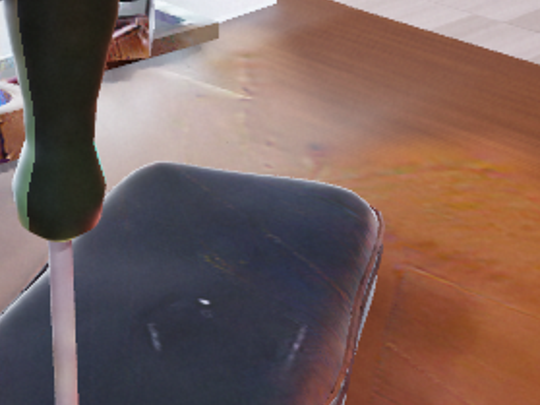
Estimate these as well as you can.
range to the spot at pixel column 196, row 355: 480 millimeters
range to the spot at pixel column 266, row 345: 490 millimeters
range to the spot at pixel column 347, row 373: 517 millimeters
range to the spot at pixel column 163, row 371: 470 millimeters
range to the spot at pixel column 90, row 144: 222 millimeters
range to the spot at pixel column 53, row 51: 205 millimeters
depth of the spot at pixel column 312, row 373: 487 millimeters
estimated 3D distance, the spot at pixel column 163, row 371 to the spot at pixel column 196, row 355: 15 millimeters
